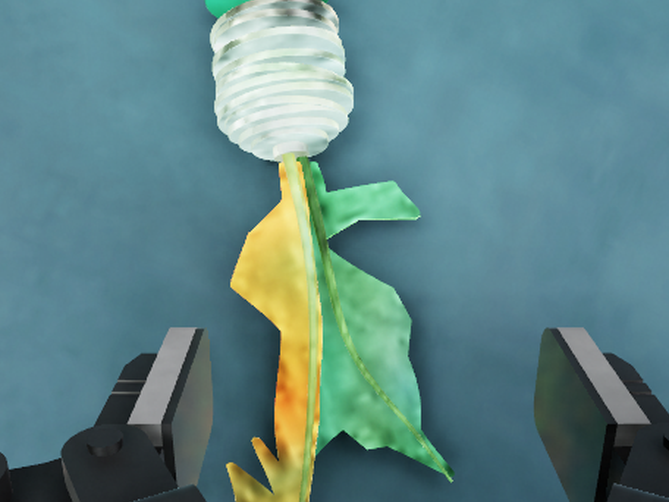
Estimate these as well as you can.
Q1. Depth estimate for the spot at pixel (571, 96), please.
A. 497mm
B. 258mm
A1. B.

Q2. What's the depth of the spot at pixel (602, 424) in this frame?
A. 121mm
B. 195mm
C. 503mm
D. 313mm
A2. A.

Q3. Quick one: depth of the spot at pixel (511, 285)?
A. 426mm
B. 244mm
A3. B.

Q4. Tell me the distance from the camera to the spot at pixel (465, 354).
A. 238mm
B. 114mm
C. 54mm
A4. A.

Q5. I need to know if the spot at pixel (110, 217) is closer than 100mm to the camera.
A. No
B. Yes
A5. A.

